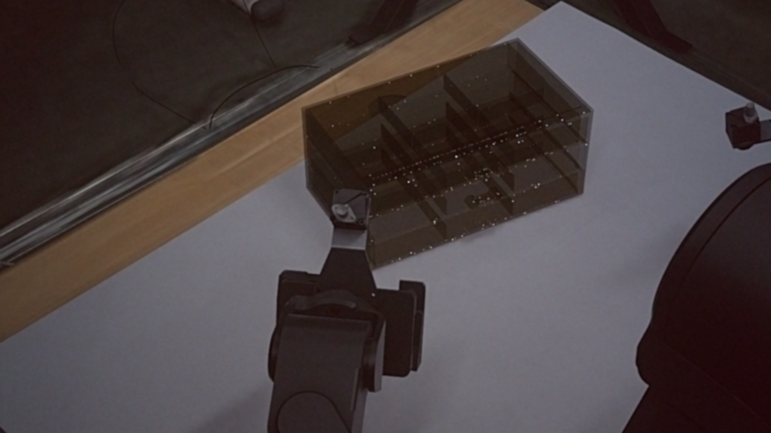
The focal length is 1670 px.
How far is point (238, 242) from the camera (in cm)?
157.3
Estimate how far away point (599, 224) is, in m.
1.58
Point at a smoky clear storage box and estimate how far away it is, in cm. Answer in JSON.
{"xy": [445, 172], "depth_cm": 150.2}
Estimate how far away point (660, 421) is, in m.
0.91
